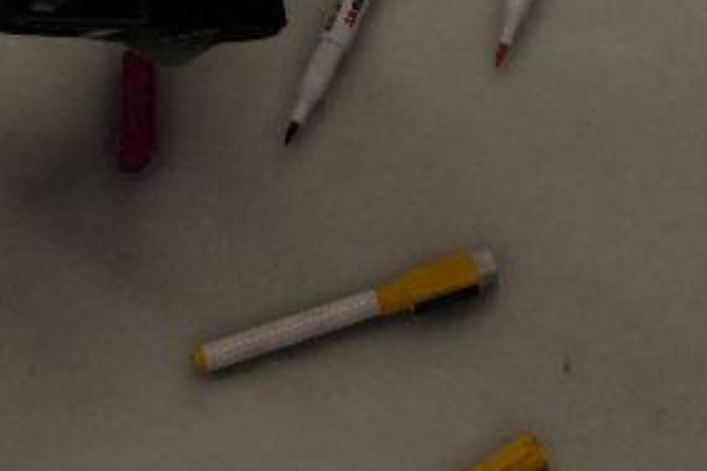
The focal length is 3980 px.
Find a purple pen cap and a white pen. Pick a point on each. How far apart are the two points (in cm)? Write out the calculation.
Purple pen cap: at (137, 145), depth ~ 137.5 cm
White pen: at (289, 328), depth ~ 135.0 cm
Gap across the image ~ 8.1 cm
Depth gap = 137.5 - 135.0 = 2.5 cm
Distance = sqrt(gap across the image**2 + depth gap**2) = sqrt(8.1**2 + 2.5**2) = 8.5 cm
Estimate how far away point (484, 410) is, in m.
1.35
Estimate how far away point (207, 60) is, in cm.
139.9
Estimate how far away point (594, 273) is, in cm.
136.7
